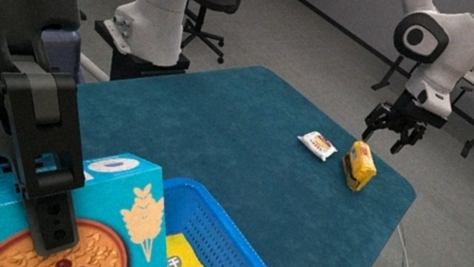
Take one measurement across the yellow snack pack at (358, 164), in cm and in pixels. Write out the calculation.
Real span ≈ 8.0 cm
Opposite edges: (345, 169), (372, 161)
Apparent span = √((372 − 345)² + (169 − 161)²) = 28 px
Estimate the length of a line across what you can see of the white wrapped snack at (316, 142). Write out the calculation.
Real span ≈ 8.9 cm
Opposite edges: (307, 133), (329, 155)
Apparent span = √((329 − 307)² + (155 − 133)²) = 31 px
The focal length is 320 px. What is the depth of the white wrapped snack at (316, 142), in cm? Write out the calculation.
Depth = focal length × real span / apparent span = 320 × 8.9 / 31 = 91.9 cm
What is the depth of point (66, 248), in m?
0.19
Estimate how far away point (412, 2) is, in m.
0.74
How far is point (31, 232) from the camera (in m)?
0.18
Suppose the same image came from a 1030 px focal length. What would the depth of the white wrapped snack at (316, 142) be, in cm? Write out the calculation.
Depth = focal length × real span / apparent span = 1030 × 8.9 / 31 = 295.7 cm
